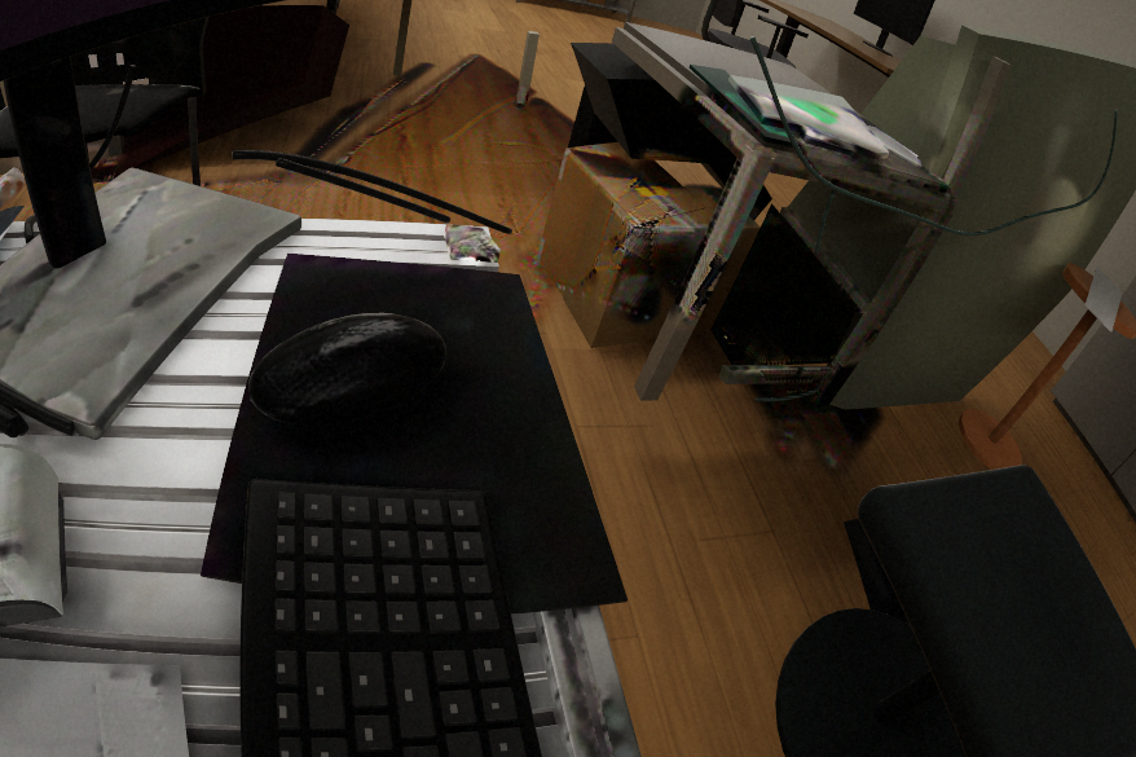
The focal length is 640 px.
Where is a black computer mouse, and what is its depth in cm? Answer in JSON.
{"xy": [338, 382], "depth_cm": 31.0}
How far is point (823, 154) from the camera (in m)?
0.96
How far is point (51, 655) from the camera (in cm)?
20.7
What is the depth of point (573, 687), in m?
0.25
